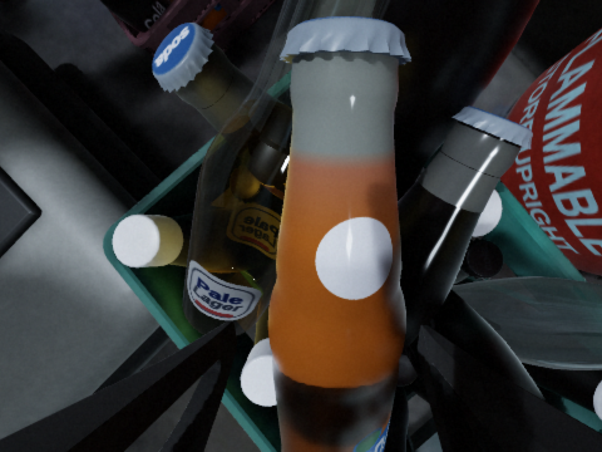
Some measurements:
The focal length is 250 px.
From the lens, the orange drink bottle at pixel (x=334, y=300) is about 7 centimetres away.
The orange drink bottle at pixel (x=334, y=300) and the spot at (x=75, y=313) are 29 centimetres apart.
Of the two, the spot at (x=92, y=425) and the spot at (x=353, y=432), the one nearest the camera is the spot at (x=92, y=425).
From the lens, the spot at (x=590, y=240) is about 21 centimetres away.
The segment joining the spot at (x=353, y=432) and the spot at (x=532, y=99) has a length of 37 centimetres.
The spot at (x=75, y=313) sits 26 centimetres from the camera.
